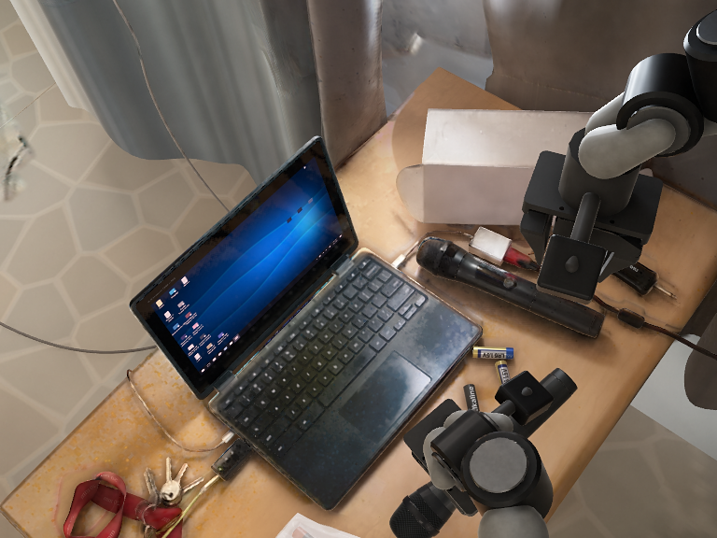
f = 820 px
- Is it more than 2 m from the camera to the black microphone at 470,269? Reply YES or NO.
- NO
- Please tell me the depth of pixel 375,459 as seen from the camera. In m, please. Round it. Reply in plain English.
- In camera coordinates, pixel 375,459 has a depth of 0.97 m.
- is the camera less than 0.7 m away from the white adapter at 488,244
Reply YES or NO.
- NO
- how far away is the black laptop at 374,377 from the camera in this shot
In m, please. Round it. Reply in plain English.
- Judging by eye, the black laptop at 374,377 is 1.02 m from the camera.
